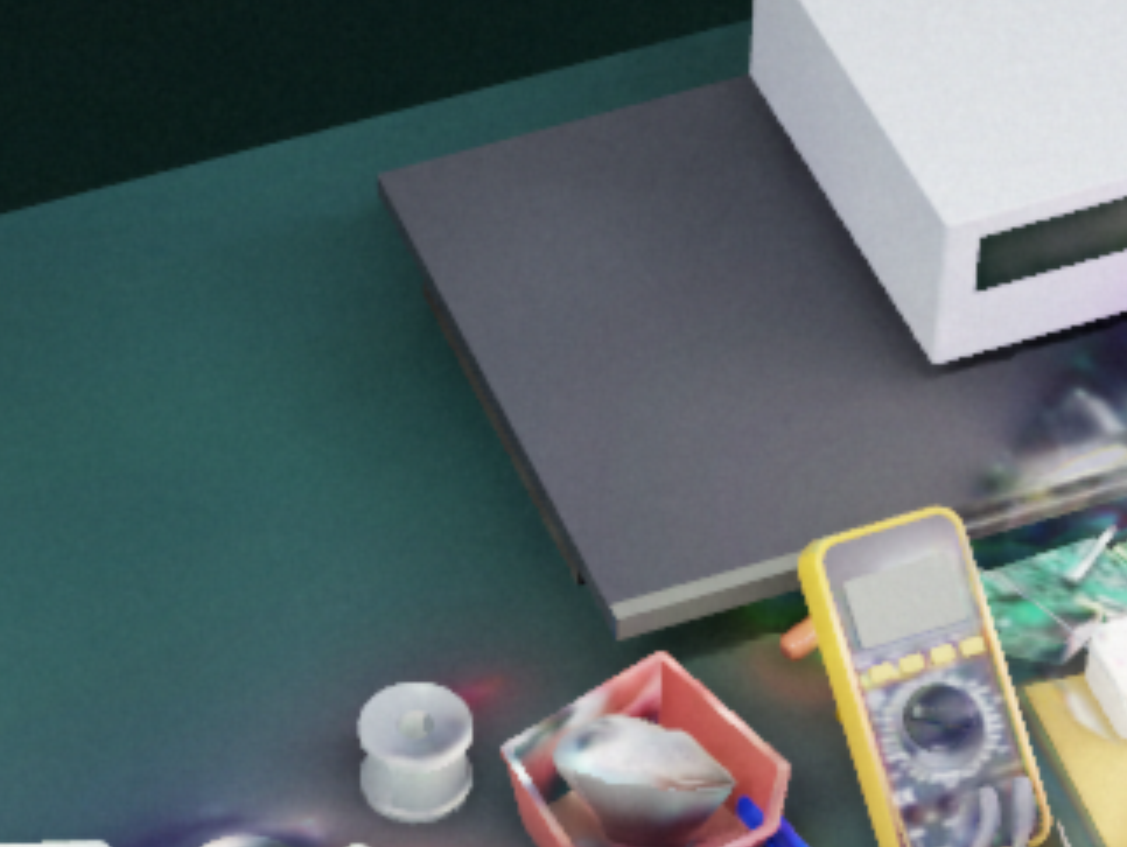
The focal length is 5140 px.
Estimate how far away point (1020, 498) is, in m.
2.724
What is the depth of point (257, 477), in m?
2.902
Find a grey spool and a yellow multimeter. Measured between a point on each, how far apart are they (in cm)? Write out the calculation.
Grey spool: pixel (421, 719), depth ≈ 272.2 cm
Yellow multimeter: pixel (939, 796), depth ≈ 265.2 cm
Offset across the image ≈ 26.3 cm
Depth offset = 272.2 - 265.2 = 7.0 cm
Distance = sqrt(offset across the image^2 + depth offset^2) = sqrt(26.3^2 + 7.0^2) = 27.2 cm
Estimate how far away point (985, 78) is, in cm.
275.9
